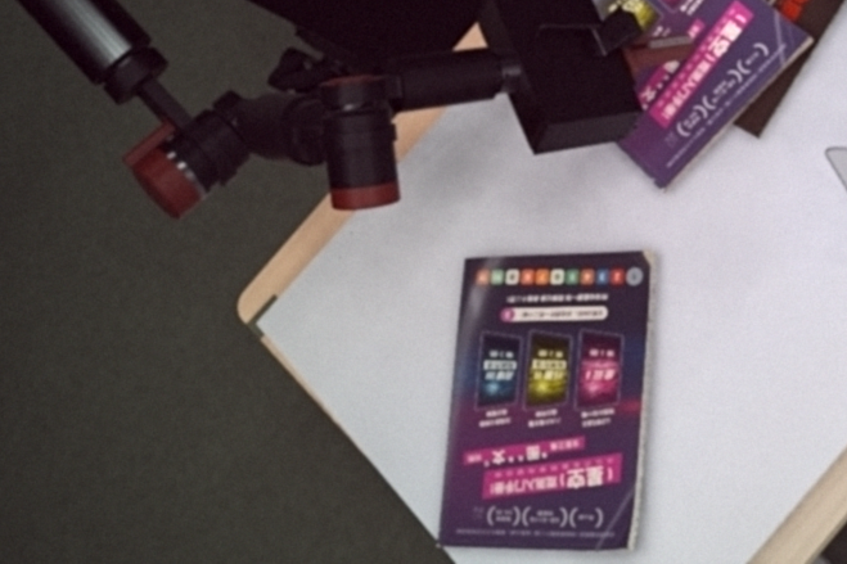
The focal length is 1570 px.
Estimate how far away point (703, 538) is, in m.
1.28
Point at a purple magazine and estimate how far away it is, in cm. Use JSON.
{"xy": [519, 343], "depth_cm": 138.2}
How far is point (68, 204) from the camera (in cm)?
248.7
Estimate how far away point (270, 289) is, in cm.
152.5
